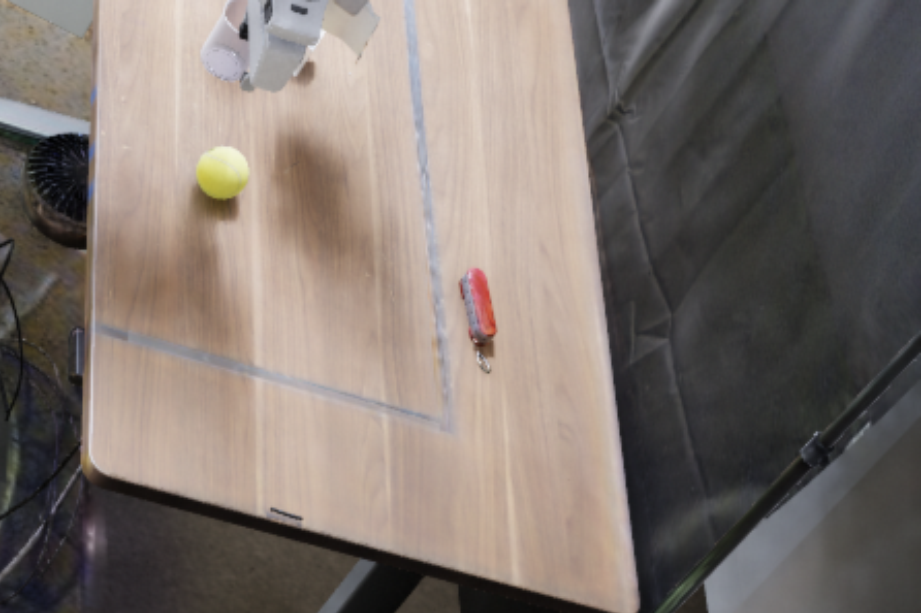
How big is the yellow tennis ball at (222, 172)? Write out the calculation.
Actual size ≈ 6.7 cm
Edges: (196, 172), (249, 172)
Size in pixels = 249 - 196 = 53 px
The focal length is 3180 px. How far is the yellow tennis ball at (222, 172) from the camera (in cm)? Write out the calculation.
Distance from the camera = focal length * actual size / size in pixels = 3180 * 6.7 / 53 = 402.0 cm
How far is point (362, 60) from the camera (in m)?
4.349
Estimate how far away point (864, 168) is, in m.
3.821
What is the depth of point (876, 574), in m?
4.860
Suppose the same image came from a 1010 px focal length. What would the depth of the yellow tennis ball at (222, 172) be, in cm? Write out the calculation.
Distance from the camera = focal length * actual size / size in pixels = 1010 * 6.7 / 53 = 127.7 cm
